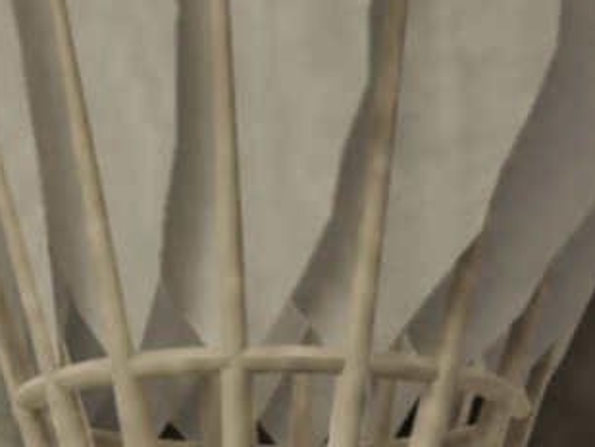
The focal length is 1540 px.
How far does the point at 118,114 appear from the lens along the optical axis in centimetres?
9.0

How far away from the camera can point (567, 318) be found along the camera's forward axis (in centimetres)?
10.3

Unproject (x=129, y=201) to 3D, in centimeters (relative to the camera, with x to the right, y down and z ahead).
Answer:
(-1.0, -0.1, 9.0)

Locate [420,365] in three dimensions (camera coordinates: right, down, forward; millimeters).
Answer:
(7, 9, 92)

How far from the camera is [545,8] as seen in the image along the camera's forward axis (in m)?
0.09

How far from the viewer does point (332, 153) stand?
0.288 ft

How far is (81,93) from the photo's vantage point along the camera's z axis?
9.2 centimetres

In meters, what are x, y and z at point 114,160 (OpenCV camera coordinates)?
(-0.011, -0.004, 0.091)

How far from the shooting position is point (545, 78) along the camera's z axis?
9.5 cm

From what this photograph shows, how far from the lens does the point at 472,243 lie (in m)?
0.09

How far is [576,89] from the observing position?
96 millimetres

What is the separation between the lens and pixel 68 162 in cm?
9.5
